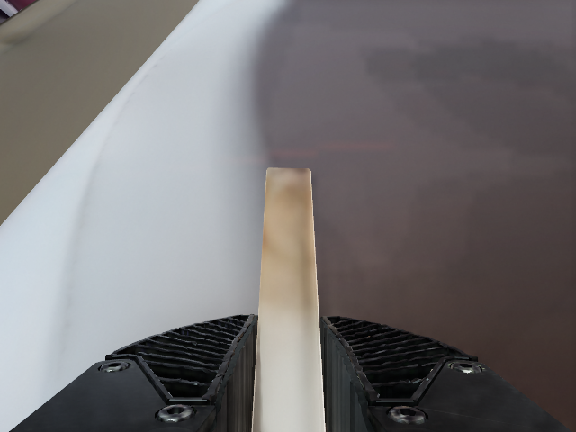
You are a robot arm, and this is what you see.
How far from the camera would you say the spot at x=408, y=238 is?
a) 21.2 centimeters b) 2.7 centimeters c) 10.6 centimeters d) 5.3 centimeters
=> a) 21.2 centimeters
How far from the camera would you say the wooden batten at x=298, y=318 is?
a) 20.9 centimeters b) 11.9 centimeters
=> b) 11.9 centimeters
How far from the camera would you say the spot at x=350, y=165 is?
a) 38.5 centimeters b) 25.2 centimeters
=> b) 25.2 centimeters
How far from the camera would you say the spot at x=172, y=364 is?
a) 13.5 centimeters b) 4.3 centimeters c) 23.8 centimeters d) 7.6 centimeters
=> d) 7.6 centimeters
